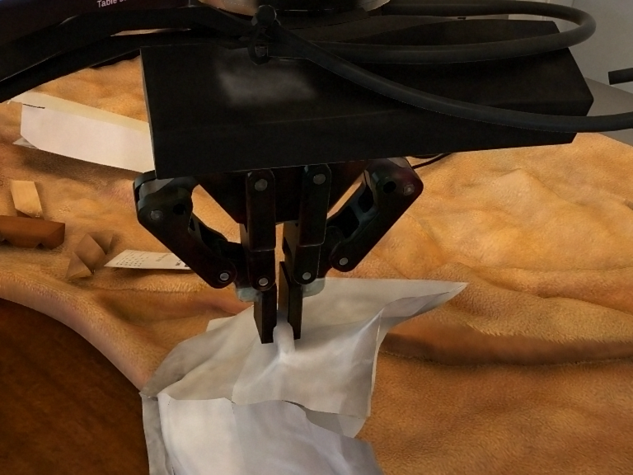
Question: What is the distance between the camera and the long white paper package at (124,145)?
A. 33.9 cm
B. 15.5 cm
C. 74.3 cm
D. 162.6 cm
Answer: C

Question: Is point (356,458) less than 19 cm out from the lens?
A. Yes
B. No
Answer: B

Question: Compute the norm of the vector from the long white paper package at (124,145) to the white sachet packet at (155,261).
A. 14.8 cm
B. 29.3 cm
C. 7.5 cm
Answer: A

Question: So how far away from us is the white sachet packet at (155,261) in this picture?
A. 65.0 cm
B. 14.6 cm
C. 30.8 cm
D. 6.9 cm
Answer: A

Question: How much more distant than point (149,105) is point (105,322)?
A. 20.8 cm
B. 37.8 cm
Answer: B

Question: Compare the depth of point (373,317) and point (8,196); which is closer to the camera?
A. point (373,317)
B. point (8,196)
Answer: A

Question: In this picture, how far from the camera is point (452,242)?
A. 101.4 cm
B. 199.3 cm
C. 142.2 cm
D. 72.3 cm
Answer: D

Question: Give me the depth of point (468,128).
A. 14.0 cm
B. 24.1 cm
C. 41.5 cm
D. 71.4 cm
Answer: B

